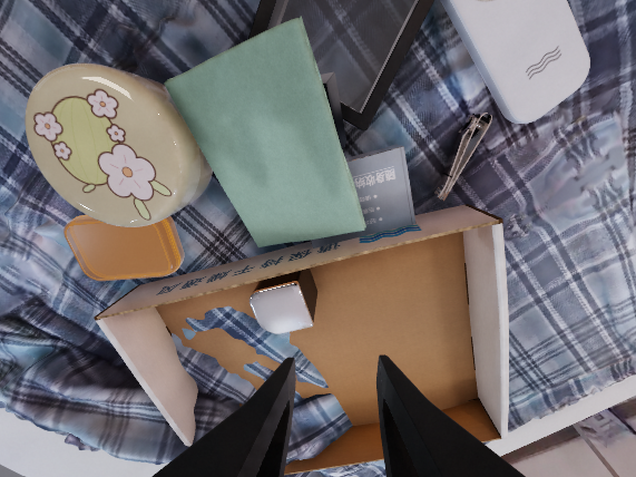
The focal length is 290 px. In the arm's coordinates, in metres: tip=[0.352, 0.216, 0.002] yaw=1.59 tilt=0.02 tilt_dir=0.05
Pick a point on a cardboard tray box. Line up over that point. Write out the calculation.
Cardboard tray box: pixel (441, 295)
Where the gripper would land: (336, 261)
Gap right in the picture ≈ 0.078 m
Gap up in the picture ≈ -0.029 m
Picture right, in the arm's axes = (cos(yaw), sin(yaw)) = (cos(1.59), sin(1.59)) = (-0.019, 1.000)
Picture up, in the arm's axes = (-sin(yaw), cos(yaw)) = (-1.000, -0.019)
Move = gap right * picture right + gap up * picture up = 0.078 * (-0.019, 1.000) + (-0.029) * (-1.000, -0.019) = (0.028, 0.079) m
New position = tip + move = (0.352, 0.216) + (0.028, 0.079) = (0.380, 0.295) m
Length of the move = sqrt(0.028^2 + 0.079^2) = 0.084 m
Lined up before moving (within 0.02 m)? 0.084 >= 0.02, so no
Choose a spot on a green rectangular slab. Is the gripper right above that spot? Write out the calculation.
Green rectangular slab: pixel (273, 99)
Where the gripper would land: (336, 261)
Gap right in the picture ≈ -0.029 m
Gap up in the picture ≈ 0.096 m
Picture right, in the arm's axes = (cos(yaw), sin(yaw)) = (cos(1.59), sin(1.59)) = (-0.019, 1.000)
Picture up, in the arm's axes = (-sin(yaw), cos(yaw)) = (-1.000, -0.019)
Move = gap right * picture right + gap up * picture up = -0.029 * (-0.019, 1.000) + 0.096 * (-1.000, -0.019) = (-0.095, -0.031) m
New position = tip + move = (0.352, 0.216) + (-0.095, -0.031) = (0.257, 0.185) m
Length of the move = sqrt((-0.095)^2 + (-0.031)^2) = 0.100 m
Lined up (within 0.02 m)? 0.100 >= 0.02, so no
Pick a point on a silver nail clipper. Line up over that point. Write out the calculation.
Silver nail clipper: pixel (451, 173)
Where the gripper would land: (336, 261)
Gap right in the picture ≈ 0.068 m
Gap up in the picture ≈ 0.061 m
Picture right, in the arm's axes = (cos(yaw), sin(yaw)) = (cos(1.59), sin(1.59)) = (-0.019, 1.000)
Picture up, in the arm's axes = (-sin(yaw), cos(yaw)) = (-1.000, -0.019)
Move = gap right * picture right + gap up * picture up = 0.068 * (-0.019, 1.000) + 0.061 * (-1.000, -0.019) = (-0.062, 0.067) m
New position = tip + move = (0.352, 0.216) + (-0.062, 0.067) = (0.290, 0.283) m
Length of the move = sqrt((-0.062)^2 + 0.067^2) = 0.091 m
Lined up before moving (within 0.02 m)? 0.091 >= 0.02, so no
